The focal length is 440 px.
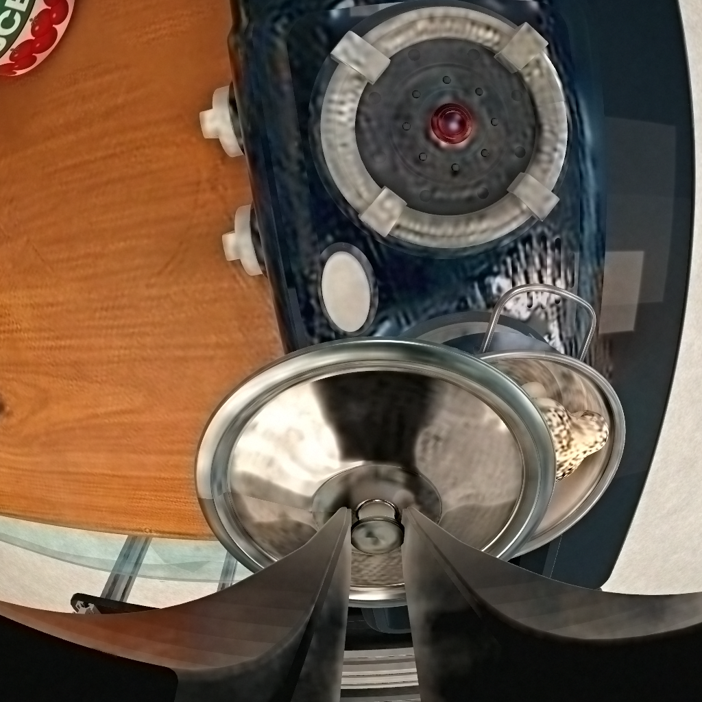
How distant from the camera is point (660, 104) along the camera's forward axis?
0.115 m

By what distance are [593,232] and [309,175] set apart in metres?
0.104

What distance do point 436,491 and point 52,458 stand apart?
26.9 centimetres

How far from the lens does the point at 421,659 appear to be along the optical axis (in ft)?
0.241

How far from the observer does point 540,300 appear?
6.01 inches

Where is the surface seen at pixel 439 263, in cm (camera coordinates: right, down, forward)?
(3.1, -3.0, 14.7)

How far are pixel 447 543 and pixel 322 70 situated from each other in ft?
0.441

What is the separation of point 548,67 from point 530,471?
0.125m

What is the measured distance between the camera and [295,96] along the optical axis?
0.402 ft

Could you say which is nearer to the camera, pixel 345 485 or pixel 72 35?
pixel 345 485

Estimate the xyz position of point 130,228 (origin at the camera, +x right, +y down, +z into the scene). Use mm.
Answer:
(-103, -56, 180)

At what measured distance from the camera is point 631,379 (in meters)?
0.165

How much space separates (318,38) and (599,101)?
9.8 centimetres

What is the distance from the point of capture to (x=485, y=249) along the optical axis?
0.144 metres

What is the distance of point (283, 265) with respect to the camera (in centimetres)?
14.6

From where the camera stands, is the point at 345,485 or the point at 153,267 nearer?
the point at 345,485

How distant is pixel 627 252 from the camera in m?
0.141

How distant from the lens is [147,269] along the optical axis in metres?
0.189

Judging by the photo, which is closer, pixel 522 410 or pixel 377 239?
pixel 522 410

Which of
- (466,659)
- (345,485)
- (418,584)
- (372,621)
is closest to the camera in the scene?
(466,659)

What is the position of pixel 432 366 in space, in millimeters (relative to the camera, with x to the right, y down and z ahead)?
(18, 3, 93)

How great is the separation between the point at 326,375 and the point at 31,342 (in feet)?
0.691

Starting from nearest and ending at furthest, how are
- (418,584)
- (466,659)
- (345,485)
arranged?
(466,659), (418,584), (345,485)
